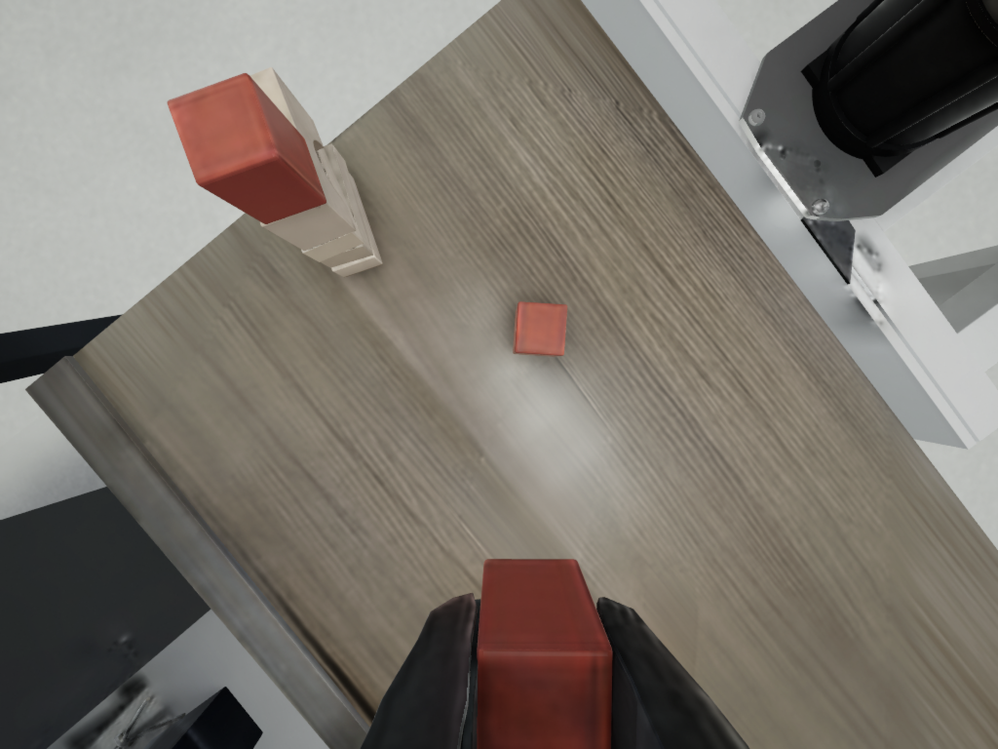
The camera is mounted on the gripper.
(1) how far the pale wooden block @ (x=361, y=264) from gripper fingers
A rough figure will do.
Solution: About 0.21 m straight-line.
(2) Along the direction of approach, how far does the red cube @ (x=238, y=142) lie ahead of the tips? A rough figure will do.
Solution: Roughly 0.02 m ahead of the tips.
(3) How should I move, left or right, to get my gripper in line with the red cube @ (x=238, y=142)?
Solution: I'm going with left.
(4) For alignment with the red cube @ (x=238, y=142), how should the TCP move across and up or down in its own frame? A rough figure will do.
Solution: The gripper should go 0.09 m left and 0.15 m up.
